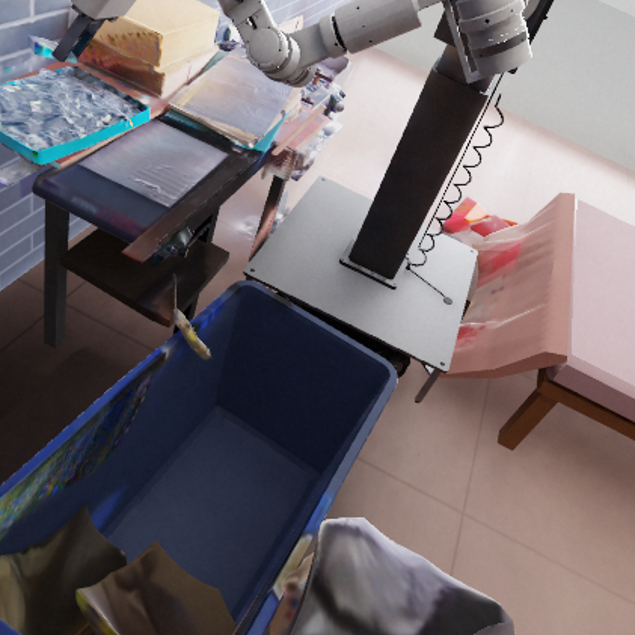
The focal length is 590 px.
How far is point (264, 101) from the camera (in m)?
1.429
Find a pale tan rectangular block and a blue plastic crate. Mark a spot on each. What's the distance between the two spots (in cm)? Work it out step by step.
Pale tan rectangular block: pixel (166, 9), depth ≈ 137.9 cm
Blue plastic crate: pixel (267, 421), depth ≈ 143.7 cm
Offset across the image ≈ 100.0 cm
Depth offset = 143.7 - 137.9 = 5.8 cm
Distance = √(offset across the image² + depth offset²) = √(100.0² + 5.8²) = 100.2 cm
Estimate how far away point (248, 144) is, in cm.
133.5
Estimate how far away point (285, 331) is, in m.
1.271
